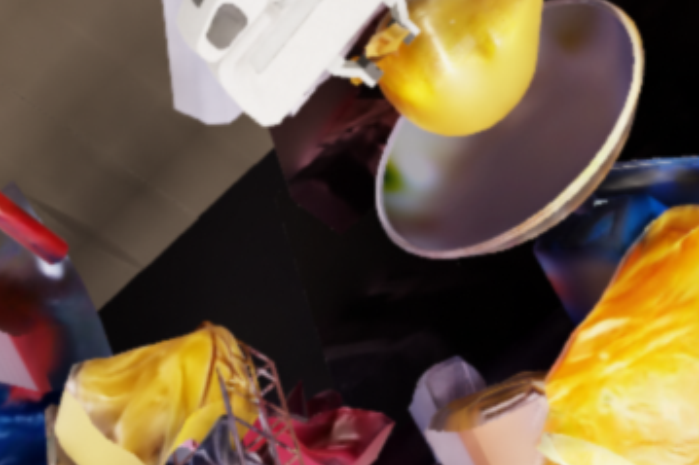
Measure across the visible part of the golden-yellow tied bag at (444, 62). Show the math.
Real size: about 13.5 cm
Edges: (381, 90), (540, 22)
Size in pixels = sqrt((540 - 381)^2 + (90 - 22)^2) = 173 px
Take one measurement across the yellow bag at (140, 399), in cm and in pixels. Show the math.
Real size: about 18.2 cm
Edges: (76, 464), (213, 327)
Size in pixels = sqrt((213 - 76)^2 + (464 - 327)^2) = 194 px
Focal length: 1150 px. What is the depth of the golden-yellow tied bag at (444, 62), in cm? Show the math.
Depth = focal length * real size / size in pixels = 1150 * 13.5 / 173 = 89.7 cm
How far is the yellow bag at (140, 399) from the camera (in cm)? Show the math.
Depth = focal length * real size / size in pixels = 1150 * 18.2 / 194 = 107.9 cm
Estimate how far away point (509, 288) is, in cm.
218.1
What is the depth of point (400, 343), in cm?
224.6
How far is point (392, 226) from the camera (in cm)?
101.1
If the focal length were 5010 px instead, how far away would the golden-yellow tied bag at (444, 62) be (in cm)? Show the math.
Depth = focal length * real size / size in pixels = 5010 * 13.5 / 173 = 391.0 cm
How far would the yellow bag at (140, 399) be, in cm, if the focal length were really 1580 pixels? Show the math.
Depth = focal length * real size / size in pixels = 1580 * 18.2 / 194 = 148.2 cm
